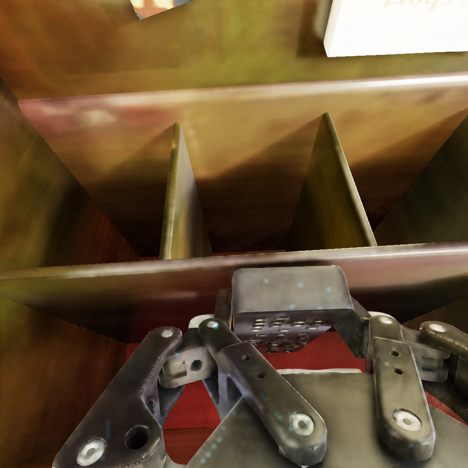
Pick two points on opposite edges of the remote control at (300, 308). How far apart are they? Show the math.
Actual size ≈ 5.6 cm
Edge pixels: (232, 311), (353, 307)
Size in the image = √((353 - 232)² + (311 - 307)²) = 121 px
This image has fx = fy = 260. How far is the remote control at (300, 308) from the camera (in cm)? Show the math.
Depth = focal length · actual size / size in the image = 260 · 5.6 / 121 = 12.0 cm
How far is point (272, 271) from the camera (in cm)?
13.1
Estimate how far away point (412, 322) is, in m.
0.31
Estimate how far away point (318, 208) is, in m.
0.24
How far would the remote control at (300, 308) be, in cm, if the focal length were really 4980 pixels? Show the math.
Depth = focal length · actual size / size in the image = 4980 · 5.6 / 121 = 230.5 cm
